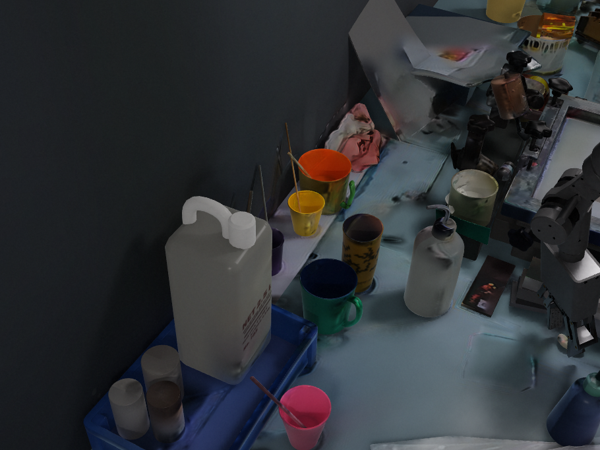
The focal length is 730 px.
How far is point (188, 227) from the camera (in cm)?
92.7
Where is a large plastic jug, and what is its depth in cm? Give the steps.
Location: (227, 317)
Edges: (170, 289), (271, 290)
Size in the image = √((271 − 170)² + (290 − 289)²) = 101 px
Actual size ≈ 14.1 cm
Depth = focal length × actual size / size in the image = 730 × 14.1 / 101 = 101.9 cm
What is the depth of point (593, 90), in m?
1.644
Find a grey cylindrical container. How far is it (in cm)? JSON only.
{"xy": [132, 404], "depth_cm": 92.7}
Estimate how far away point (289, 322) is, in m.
1.086
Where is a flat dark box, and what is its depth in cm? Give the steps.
Location: (490, 291)
Edges: (474, 278), (502, 292)
Size in the image = √((502 − 474)² + (292 − 278)²) = 31 px
Actual size ≈ 5.2 cm
Depth = focal length × actual size / size in the image = 730 × 5.2 / 31 = 122.5 cm
